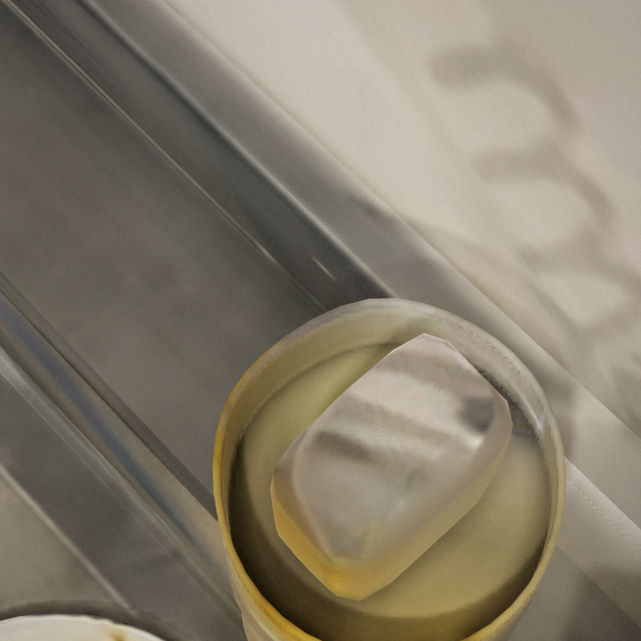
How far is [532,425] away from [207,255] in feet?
0.739

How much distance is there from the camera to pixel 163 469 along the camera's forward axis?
631 mm

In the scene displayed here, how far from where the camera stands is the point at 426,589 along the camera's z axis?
1.477ft

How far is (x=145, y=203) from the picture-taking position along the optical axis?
65.7 centimetres

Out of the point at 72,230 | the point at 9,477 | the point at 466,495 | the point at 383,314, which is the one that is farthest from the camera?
the point at 9,477

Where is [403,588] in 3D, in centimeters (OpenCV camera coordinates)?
(2.5, 8.1, 45.0)

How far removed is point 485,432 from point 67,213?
0.318 m

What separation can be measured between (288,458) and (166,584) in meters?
0.480

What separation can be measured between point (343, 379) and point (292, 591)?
0.069m

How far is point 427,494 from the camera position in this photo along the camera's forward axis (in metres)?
0.384

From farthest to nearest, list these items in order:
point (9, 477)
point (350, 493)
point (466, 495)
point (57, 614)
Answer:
point (9, 477), point (57, 614), point (466, 495), point (350, 493)

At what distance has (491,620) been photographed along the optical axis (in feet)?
1.464

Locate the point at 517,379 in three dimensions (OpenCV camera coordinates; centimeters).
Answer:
(6.0, 1.8, 45.1)

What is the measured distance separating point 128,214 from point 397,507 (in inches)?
12.10

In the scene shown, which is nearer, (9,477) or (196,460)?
(196,460)

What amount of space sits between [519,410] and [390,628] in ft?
0.259

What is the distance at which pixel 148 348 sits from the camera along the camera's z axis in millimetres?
632

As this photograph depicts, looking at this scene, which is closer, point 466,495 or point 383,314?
point 466,495

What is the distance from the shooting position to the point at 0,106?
0.676m

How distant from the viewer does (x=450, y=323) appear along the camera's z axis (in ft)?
1.479

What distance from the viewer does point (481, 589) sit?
45.0 cm

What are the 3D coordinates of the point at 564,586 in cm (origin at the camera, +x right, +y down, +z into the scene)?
(9.7, 10.5, 59.1)

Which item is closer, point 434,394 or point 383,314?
point 434,394
